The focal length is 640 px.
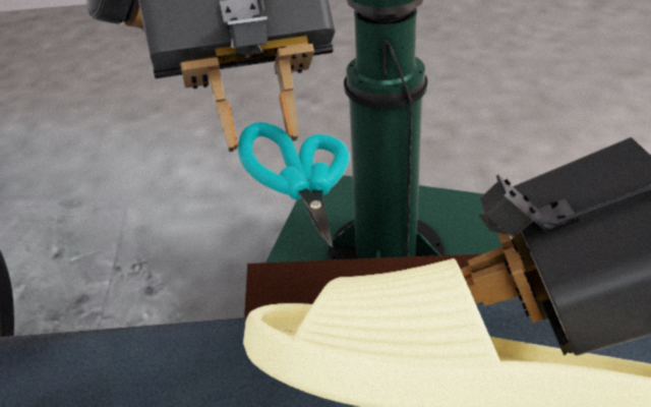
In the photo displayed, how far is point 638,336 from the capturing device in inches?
12.70

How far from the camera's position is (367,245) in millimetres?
1296

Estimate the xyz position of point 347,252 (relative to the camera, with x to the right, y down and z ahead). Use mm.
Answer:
(47, 107, 1380)

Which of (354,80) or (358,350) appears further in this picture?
(354,80)

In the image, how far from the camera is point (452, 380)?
316 millimetres

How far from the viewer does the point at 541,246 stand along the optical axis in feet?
1.175

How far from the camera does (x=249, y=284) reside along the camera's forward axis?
1.086 m

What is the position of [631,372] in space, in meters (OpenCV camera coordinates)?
(0.181, 0.100, 0.377)

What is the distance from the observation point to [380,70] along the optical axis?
3.409 feet

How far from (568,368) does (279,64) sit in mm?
293

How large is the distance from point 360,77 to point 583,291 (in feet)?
2.620

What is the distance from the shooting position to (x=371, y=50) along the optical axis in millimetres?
1021

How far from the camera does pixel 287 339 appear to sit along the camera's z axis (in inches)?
12.85

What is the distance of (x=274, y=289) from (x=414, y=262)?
0.247 meters

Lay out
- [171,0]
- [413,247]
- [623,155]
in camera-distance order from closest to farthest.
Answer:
[623,155]
[171,0]
[413,247]

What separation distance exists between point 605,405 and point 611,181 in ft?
0.446

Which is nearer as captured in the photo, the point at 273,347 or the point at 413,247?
the point at 273,347
